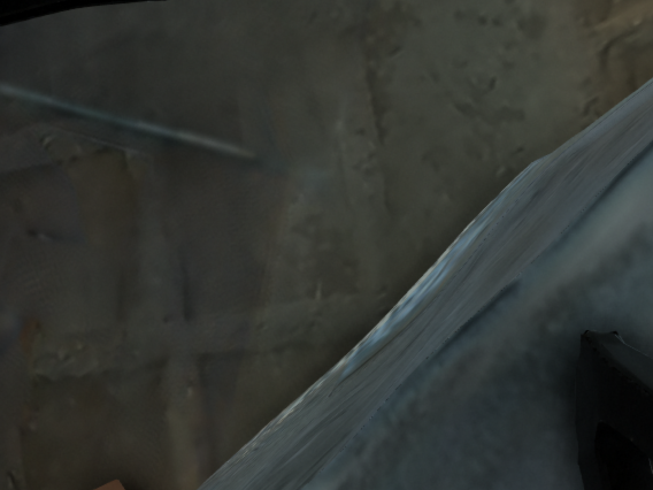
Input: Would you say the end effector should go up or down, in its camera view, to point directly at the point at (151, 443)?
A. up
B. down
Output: B.
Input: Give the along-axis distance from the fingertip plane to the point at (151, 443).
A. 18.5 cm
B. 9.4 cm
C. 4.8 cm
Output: A.
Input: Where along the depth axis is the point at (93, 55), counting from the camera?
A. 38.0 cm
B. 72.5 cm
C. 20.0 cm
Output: A.
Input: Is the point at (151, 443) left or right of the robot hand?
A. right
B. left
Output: B.
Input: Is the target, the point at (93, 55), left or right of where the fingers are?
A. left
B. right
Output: A.
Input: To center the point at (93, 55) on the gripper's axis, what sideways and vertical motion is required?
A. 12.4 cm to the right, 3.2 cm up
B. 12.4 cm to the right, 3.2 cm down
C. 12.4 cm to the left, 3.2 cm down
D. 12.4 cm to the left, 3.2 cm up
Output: C.
